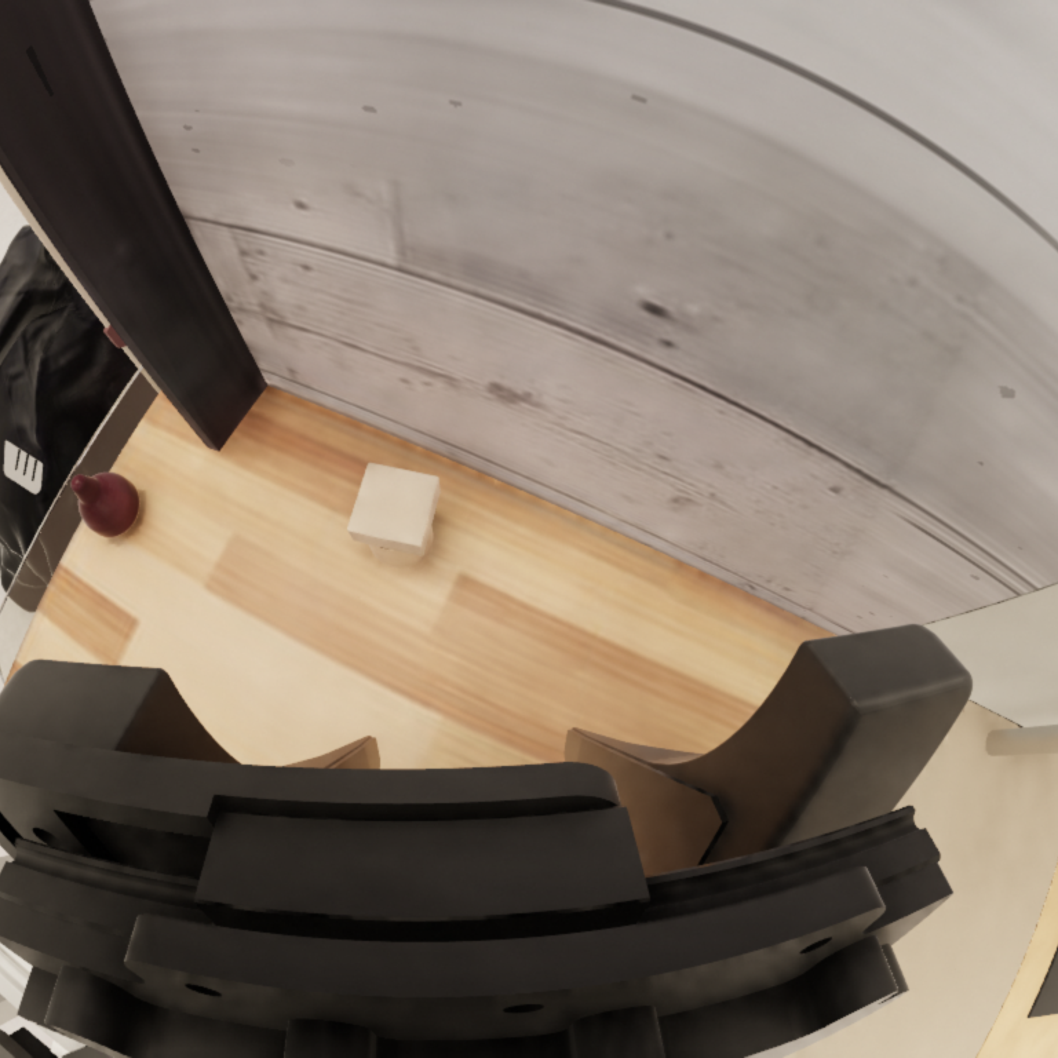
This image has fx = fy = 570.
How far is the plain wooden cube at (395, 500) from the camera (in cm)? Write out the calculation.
Actual size ≈ 3.0 cm
Endpoints: (384, 548), (403, 469)
Apparent size = √((403 − 384)² + (548 − 469)²) = 81 px
Depth = focal length × actual size ÷ apparent size = 570 × 3.0 ÷ 81 = 21.1 cm
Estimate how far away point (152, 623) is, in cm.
23.7
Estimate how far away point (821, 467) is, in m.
0.141
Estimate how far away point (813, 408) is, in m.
0.123
